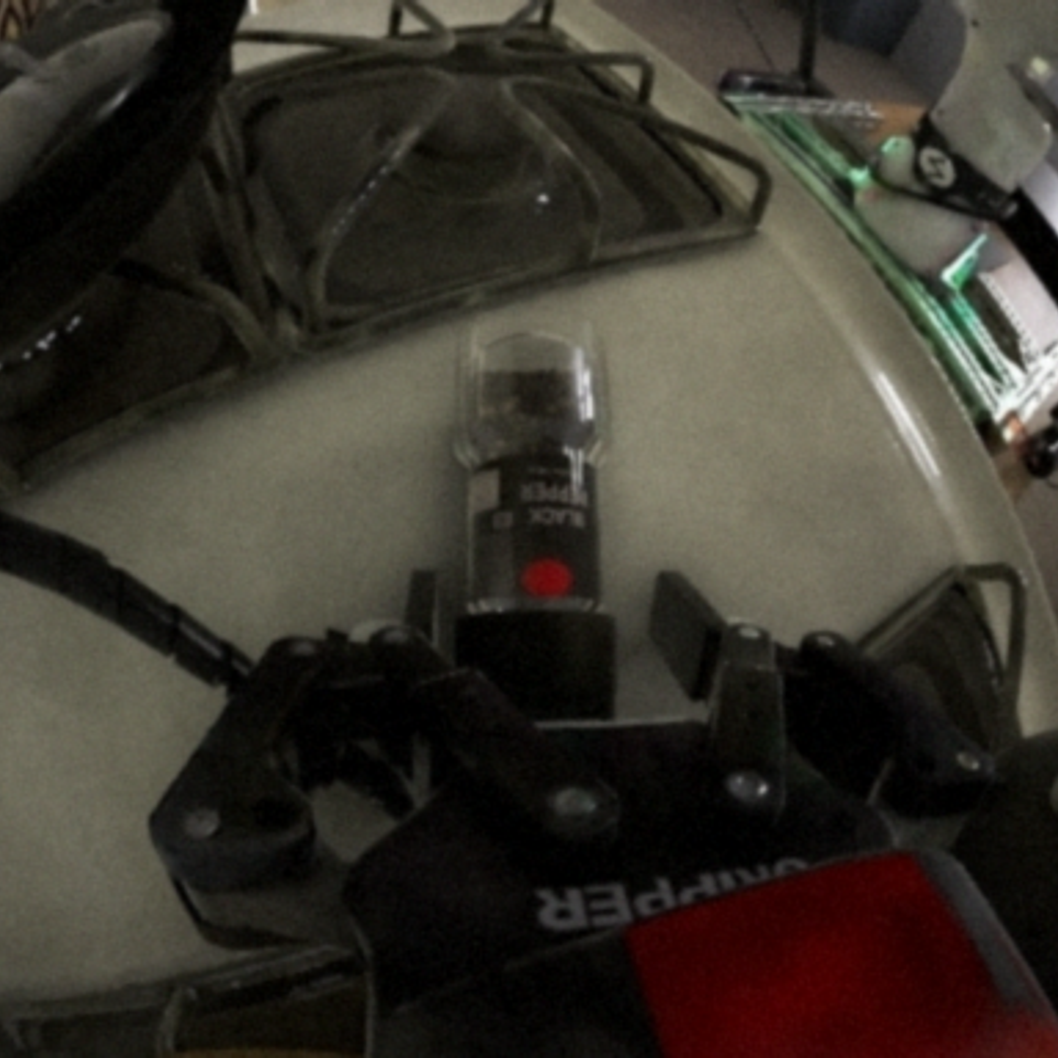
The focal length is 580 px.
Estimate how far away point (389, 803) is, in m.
0.120
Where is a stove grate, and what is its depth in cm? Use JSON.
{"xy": [436, 307], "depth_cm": 18.9}
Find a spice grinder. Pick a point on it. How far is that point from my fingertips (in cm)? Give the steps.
Where the fingertips would meet: pixel (543, 592), depth ≈ 16.8 cm
Spice grinder: pixel (522, 389), depth ≈ 13.9 cm
Forward = object depth - fingertip depth = 13.9 - 16.8 = -2.9 cm
Right of the fingertips ≈ -0.9 cm
Down from the fingertips ≈ -5.3 cm
Distance = √(forward² + right² + down²) = √((-2.9)² + (-0.9)² + (-5.3)²) = 6.1 cm
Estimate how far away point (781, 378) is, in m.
0.204
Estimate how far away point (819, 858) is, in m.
0.061
